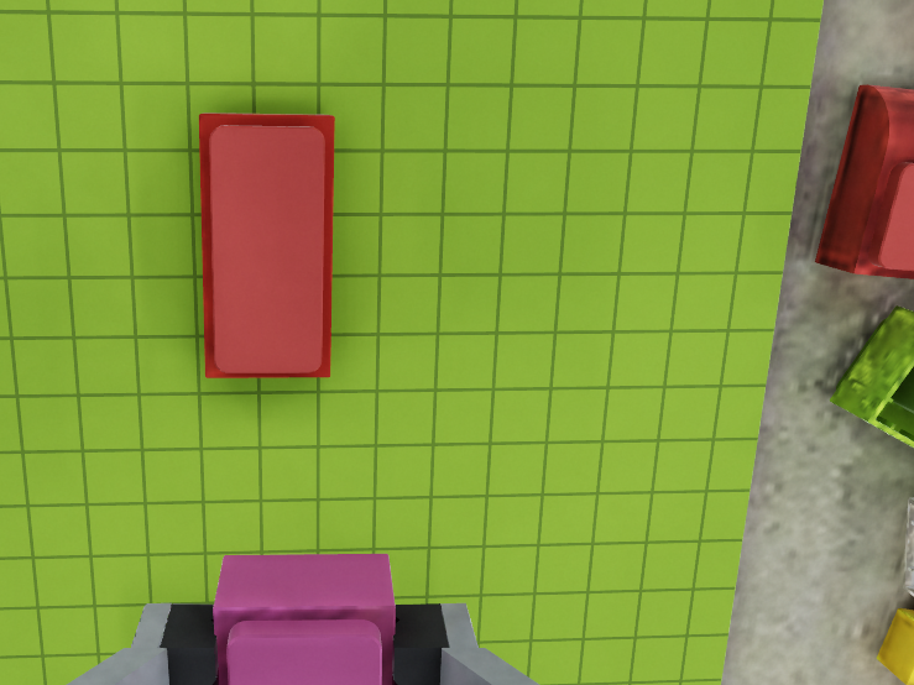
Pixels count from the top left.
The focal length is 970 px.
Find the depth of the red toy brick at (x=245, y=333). I'd estimate 238 millimeters.
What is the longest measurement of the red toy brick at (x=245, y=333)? Estimated 63 millimeters.
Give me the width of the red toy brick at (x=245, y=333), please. Probably around 32 millimeters.
